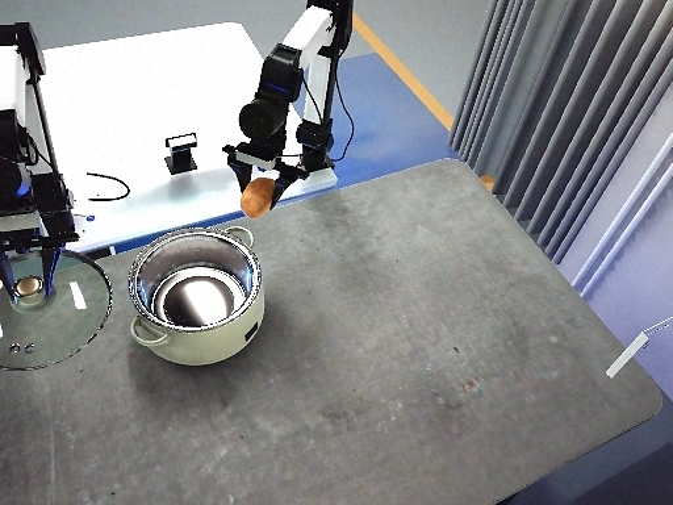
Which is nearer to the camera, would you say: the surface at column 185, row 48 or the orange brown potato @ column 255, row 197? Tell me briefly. Pretty sure it's the orange brown potato @ column 255, row 197.
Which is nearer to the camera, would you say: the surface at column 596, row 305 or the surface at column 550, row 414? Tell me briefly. Pretty sure it's the surface at column 550, row 414.
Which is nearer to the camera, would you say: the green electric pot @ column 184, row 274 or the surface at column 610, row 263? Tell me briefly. Pretty sure it's the green electric pot @ column 184, row 274.
